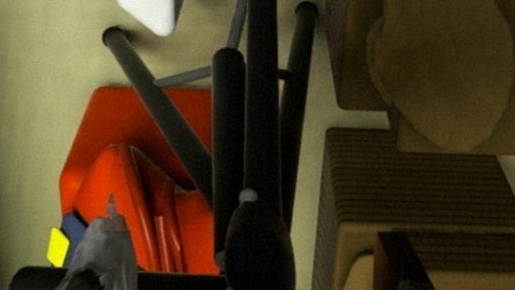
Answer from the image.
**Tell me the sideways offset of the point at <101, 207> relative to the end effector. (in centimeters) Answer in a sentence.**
Centering the tool tip on the point at <101, 207> calls for a sideways translation of 6.3 cm left.

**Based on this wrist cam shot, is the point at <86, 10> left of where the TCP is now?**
yes

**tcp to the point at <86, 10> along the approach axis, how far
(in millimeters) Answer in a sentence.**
Along where the gripper points, the separation between its tips and the point at <86, 10> is 216 mm.

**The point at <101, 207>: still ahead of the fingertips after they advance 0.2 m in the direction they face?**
no

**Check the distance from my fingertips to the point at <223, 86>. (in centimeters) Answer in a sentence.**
From the end effector fingertips to the point at <223, 86> it is 7.5 cm.

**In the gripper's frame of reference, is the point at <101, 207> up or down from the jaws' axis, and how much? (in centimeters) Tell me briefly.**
You'd move 3.6 cm down.

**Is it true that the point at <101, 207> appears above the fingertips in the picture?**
Yes.

